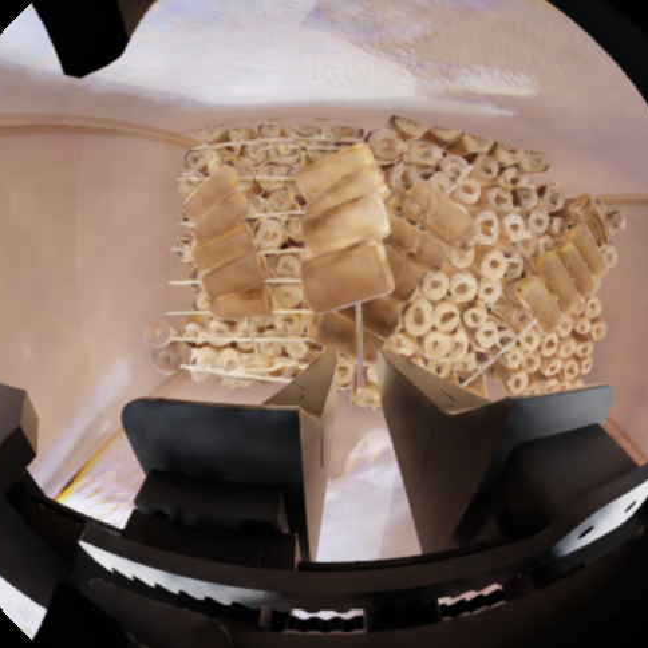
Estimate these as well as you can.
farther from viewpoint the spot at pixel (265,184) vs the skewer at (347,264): The spot at pixel (265,184)
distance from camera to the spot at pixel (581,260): 14 cm
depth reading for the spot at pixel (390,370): 9 cm
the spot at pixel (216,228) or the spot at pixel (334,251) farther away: The spot at pixel (216,228)
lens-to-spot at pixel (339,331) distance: 15 cm
